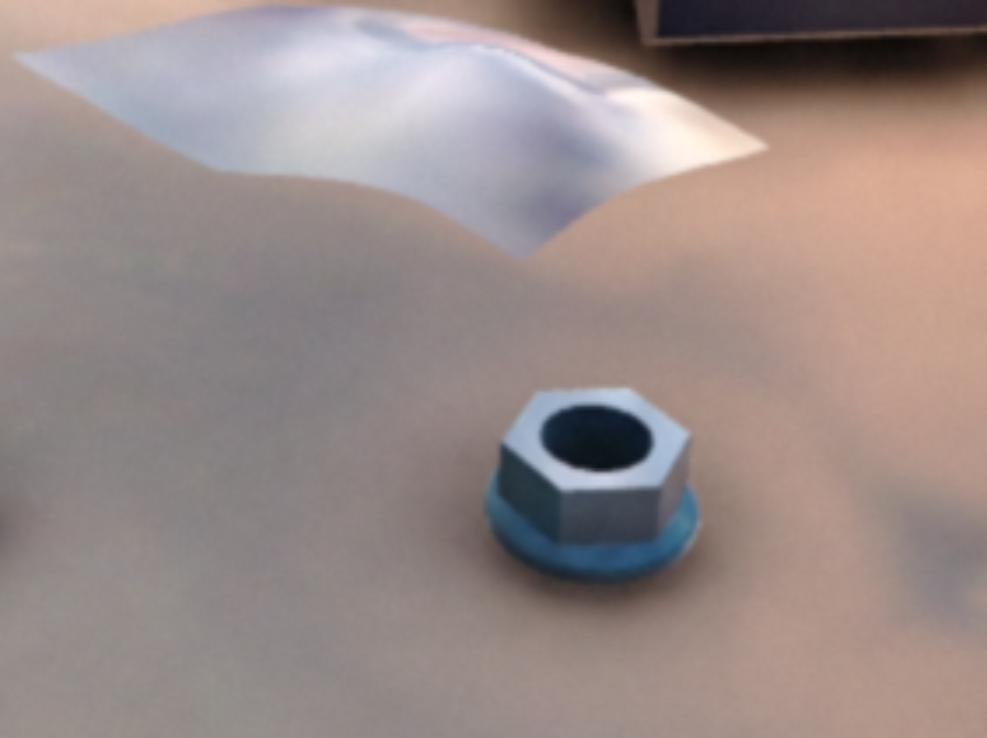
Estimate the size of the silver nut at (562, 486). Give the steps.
True size: about 1.2 cm
Opposite edges: (487, 486), (692, 486)
Apparent size = 692 - 487 = 205 px
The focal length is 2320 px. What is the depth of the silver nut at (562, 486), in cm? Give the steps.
Depth = focal length * true size / apparent size = 2320 * 1.2 / 205 = 13.6 cm
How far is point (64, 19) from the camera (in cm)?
20.2
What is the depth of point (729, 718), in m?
0.127
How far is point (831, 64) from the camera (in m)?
0.195
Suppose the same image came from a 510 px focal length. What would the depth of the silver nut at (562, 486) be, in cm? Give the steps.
Depth = focal length * true size / apparent size = 510 * 1.2 / 205 = 3.0 cm
